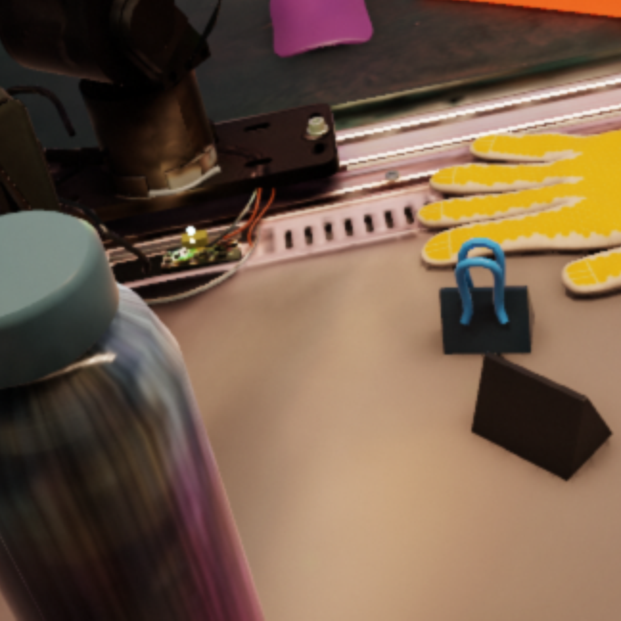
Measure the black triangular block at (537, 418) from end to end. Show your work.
Physical span ≈ 5.4 cm
Endpoints: (478, 389), (597, 448)
Span in pixels = √((597 − 478)² + (448 − 389)²) = 133 px
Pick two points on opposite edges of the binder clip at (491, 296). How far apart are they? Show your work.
Physical span ≈ 4.1 cm
Endpoints: (439, 296), (530, 296)
Span in pixels = 530 − 439 = 91 px
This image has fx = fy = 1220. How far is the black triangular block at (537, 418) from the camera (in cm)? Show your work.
Depth = focal length × physical span ÷ span in pixels = 1220 × 5.4 ÷ 133 = 49.5 cm
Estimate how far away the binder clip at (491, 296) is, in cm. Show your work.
Depth = focal length × physical span ÷ span in pixels = 1220 × 4.1 ÷ 91 = 55.0 cm
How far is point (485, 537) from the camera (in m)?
0.47
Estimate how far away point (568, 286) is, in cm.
57.3
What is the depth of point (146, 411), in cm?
32.3
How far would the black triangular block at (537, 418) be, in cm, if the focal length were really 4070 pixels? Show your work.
Depth = focal length × physical span ÷ span in pixels = 4070 × 5.4 ÷ 133 = 165.2 cm
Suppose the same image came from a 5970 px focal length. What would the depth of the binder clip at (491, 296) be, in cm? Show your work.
Depth = focal length × physical span ÷ span in pixels = 5970 × 4.1 ÷ 91 = 269.0 cm
